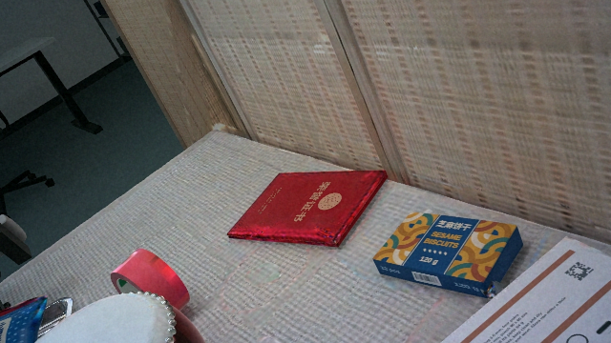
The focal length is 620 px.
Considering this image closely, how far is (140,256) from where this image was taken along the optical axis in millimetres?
838

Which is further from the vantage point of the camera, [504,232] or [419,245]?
[419,245]

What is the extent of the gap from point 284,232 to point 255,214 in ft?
0.311

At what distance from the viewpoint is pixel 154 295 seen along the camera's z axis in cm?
70.3

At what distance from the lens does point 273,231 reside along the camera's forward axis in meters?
0.922

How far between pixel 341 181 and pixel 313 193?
0.047 metres

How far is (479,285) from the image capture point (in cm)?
64.3

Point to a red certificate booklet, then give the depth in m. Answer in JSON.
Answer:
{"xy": [286, 202], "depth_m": 0.971}

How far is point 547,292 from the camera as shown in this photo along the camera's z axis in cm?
56.6

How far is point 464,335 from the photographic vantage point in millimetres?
568

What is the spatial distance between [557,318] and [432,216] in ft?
0.793

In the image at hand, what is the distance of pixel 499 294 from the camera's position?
59.0 cm

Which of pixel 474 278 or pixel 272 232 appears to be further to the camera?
pixel 272 232

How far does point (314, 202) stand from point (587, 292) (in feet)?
1.499

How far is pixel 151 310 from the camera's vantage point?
0.662 metres

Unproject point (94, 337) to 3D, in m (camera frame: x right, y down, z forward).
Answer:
(-0.229, 0.180, 0.666)

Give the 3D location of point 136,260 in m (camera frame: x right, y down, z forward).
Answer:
(-0.230, 0.121, 0.834)

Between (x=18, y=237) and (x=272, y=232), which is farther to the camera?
(x=18, y=237)
